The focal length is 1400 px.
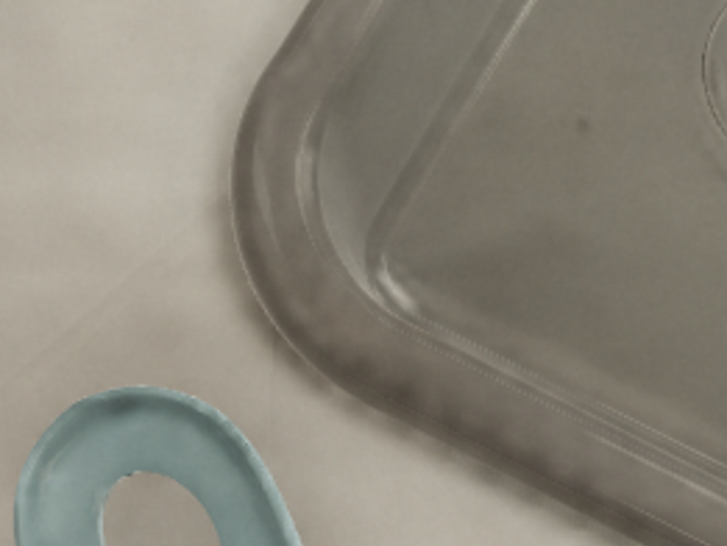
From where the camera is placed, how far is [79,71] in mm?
226

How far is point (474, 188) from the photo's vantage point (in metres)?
0.289

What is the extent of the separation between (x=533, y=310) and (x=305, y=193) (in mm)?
81

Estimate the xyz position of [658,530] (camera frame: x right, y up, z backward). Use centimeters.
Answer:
(4.2, -3.6, -19.6)

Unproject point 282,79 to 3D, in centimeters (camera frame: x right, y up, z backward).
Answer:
(-1.3, 3.0, -22.0)

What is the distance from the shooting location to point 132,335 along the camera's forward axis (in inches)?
8.26

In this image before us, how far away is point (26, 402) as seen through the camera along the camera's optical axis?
0.676 ft

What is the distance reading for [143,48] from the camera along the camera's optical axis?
227 mm

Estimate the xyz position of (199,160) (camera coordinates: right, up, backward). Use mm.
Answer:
(-25, 18, -220)

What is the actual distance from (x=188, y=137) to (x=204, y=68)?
0.013 metres

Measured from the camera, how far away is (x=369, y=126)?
0.245 metres

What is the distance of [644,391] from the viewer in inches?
10.77

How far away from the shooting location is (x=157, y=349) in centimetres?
20.9

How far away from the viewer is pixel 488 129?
294 mm

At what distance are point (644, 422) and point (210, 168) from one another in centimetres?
10.5
